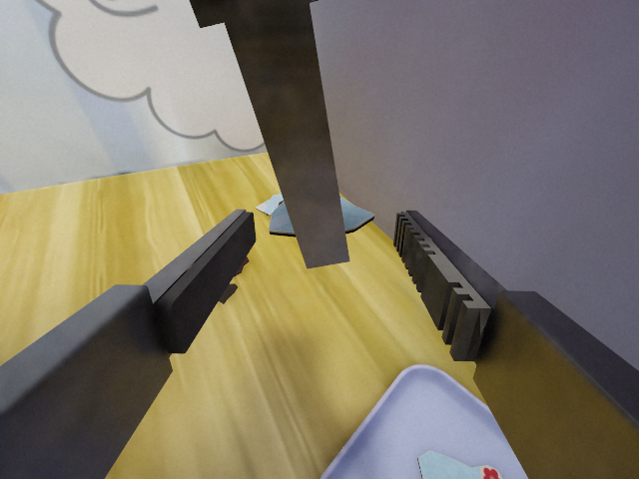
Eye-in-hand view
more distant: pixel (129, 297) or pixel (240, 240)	Pixel (240, 240).
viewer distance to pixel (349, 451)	191 millimeters.
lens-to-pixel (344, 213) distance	90 millimeters.
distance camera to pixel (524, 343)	37 millimeters.
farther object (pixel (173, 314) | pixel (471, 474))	Pixel (471, 474).
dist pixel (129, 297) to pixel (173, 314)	8 millimeters.
